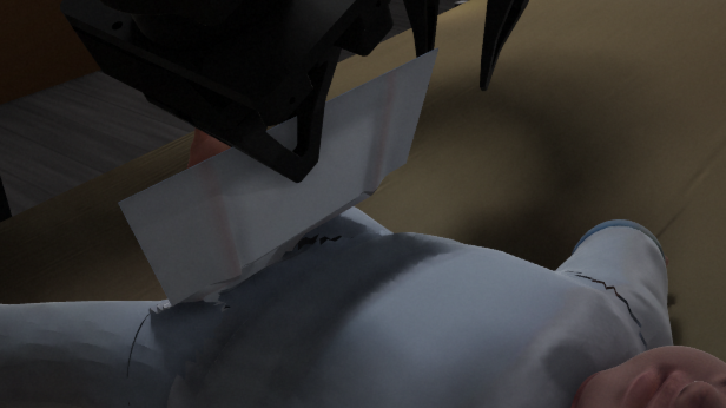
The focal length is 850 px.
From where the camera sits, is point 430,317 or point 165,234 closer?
point 165,234

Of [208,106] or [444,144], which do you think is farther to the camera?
[444,144]

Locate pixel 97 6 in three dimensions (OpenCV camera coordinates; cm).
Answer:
(-9.1, -6.8, 29.4)

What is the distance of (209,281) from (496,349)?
11.7 centimetres

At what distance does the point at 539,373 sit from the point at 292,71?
5.56 inches

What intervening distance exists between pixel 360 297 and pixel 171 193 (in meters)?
0.096

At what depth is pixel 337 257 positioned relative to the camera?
1.328ft

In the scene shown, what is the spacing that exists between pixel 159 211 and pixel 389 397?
107 millimetres

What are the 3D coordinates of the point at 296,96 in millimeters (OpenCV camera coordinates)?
(-20, -33, 260)

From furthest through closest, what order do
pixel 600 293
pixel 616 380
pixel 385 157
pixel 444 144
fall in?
pixel 444 144 → pixel 385 157 → pixel 600 293 → pixel 616 380

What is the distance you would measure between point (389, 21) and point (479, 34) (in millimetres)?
714

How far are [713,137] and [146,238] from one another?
0.558 m

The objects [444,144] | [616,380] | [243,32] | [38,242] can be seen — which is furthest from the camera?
[444,144]

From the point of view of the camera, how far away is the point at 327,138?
370mm

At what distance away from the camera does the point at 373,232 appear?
443 millimetres

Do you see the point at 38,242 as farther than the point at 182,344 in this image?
Yes

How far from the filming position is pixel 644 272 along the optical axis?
0.424 meters

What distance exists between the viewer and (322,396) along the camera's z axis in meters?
0.317

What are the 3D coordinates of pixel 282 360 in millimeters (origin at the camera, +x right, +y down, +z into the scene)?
(-33, 63, 341)

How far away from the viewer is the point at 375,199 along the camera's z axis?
0.647 meters

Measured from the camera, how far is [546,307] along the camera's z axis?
33.7cm

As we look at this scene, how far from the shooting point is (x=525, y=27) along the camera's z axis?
99.7 cm

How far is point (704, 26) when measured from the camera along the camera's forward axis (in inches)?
38.21
